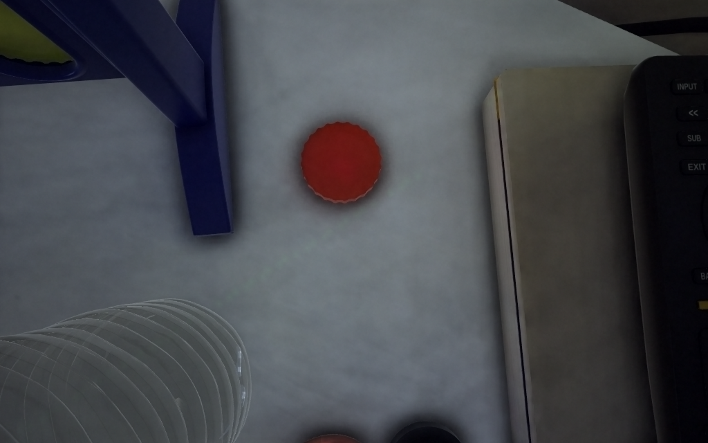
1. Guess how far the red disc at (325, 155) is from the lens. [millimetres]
~165 millimeters
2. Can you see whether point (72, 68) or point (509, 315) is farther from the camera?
point (509, 315)
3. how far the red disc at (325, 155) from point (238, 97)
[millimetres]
~46 millimeters
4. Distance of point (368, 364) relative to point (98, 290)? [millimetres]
~110 millimeters
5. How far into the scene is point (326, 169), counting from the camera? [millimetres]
~164 millimeters
